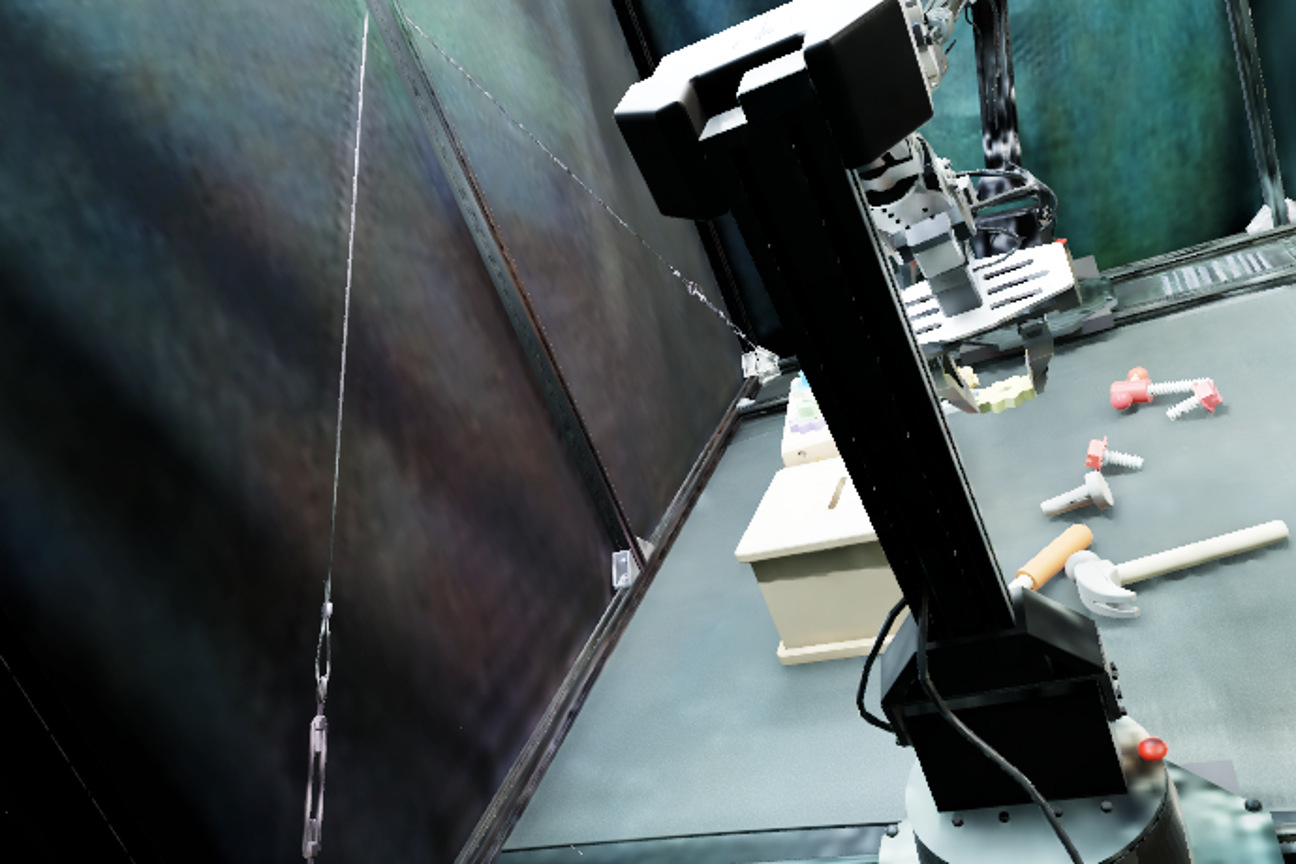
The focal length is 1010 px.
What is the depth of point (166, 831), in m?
0.555
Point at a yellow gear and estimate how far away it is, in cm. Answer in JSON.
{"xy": [1009, 393], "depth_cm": 79.8}
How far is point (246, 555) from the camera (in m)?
0.646
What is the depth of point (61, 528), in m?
0.540
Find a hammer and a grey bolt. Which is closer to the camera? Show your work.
Hammer: at (1094, 579), depth ~ 75.6 cm
Grey bolt: at (1092, 491), depth ~ 86.9 cm
Comparison: 75.6 < 86.9
Answer: hammer
